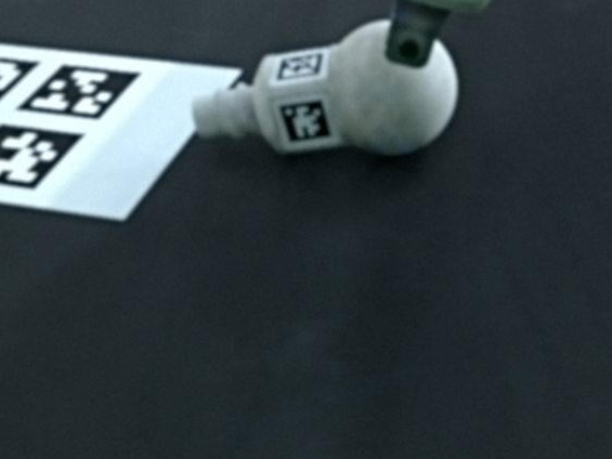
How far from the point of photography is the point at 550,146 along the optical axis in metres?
0.500

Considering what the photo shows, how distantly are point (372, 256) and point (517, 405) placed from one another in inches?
3.94

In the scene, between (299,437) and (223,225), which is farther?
(223,225)

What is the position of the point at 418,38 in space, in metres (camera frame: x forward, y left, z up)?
(0.417, -0.042, 0.072)

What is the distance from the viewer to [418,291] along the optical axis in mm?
430

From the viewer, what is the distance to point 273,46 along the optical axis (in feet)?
1.976

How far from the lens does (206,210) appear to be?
1.601 ft

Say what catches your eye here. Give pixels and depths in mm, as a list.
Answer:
- white light bulb (356,77): 472 mm

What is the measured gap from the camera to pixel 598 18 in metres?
0.592

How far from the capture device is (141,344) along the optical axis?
16.66 inches

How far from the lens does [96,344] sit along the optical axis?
1.398ft

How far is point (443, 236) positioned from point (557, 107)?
0.112 m

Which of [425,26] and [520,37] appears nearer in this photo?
[425,26]

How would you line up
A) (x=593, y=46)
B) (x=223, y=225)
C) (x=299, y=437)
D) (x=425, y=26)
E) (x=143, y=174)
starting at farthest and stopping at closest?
1. (x=593, y=46)
2. (x=143, y=174)
3. (x=223, y=225)
4. (x=425, y=26)
5. (x=299, y=437)

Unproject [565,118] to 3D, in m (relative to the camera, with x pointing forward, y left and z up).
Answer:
(0.517, -0.122, 0.052)

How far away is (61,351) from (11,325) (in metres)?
0.028

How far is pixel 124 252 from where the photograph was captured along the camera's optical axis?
470 mm

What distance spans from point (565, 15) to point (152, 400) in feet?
1.084
